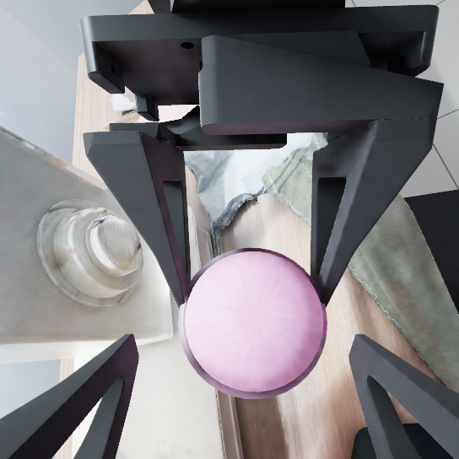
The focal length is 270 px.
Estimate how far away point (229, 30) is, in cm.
7.4
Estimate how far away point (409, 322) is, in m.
0.209
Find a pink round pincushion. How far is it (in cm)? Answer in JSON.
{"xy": [232, 344], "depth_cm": 9.7}
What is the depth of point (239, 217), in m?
0.314
